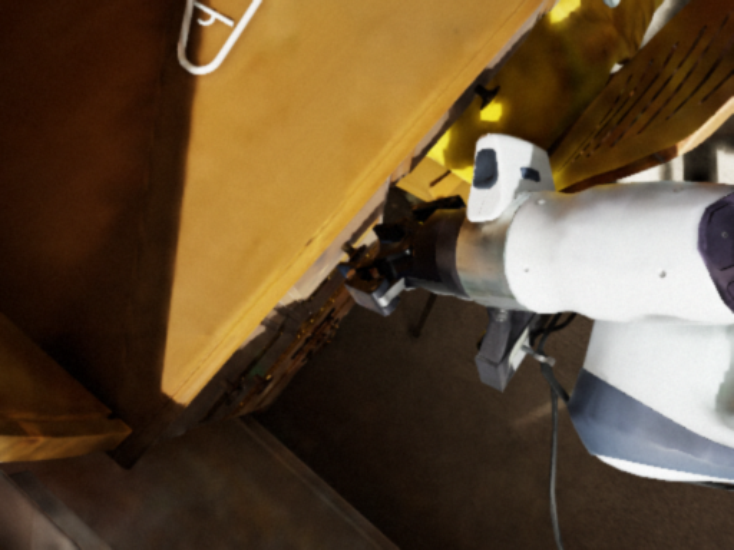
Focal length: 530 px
Input: I'd like the distance from the camera to the white clothes hanger at pixel column 182, row 62.
Output: 46.6cm
Input: I'd like the distance from the camera to the spot at pixel column 330, row 288.
Output: 71.8cm
Input: I'd like the distance from the camera to the spot at pixel column 488, row 374.
Output: 43.7cm
Input: I'd like the distance from the camera to the spot at pixel column 731, row 337.
Output: 34.1cm
Input: I'd like the distance from the camera to the spot at pixel column 554, row 15.
Output: 73.5cm
Input: I'd like the distance from the camera to the spot at pixel column 458, row 178.
Output: 80.0cm
Input: Is it the case that the spot at pixel column 651, row 216 lies farther from the camera than the spot at pixel column 605, row 434?
Output: No
